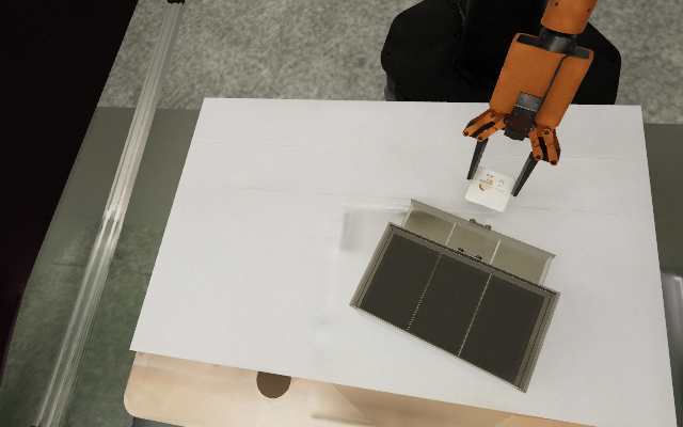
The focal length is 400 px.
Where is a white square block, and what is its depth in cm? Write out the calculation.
Pixel: (481, 190)
Opposite edges: (470, 181), (509, 196)
Size in pixels = sqrt((509 - 470)^2 + (196 - 181)^2) = 42 px
Actual size ≈ 5.7 cm
Distance = focal length * actual size / size in pixels = 400 * 5.7 / 42 = 54.3 cm
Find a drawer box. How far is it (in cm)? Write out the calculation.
Pixel: (474, 322)
Opposite edges: (375, 248), (548, 329)
Size in pixels = sqrt((548 - 375)^2 + (329 - 248)^2) = 191 px
Actual size ≈ 23.0 cm
Distance = focal length * actual size / size in pixels = 400 * 23.0 / 191 = 48.2 cm
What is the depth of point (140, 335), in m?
0.67
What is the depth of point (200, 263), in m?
0.70
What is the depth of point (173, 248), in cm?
71.5
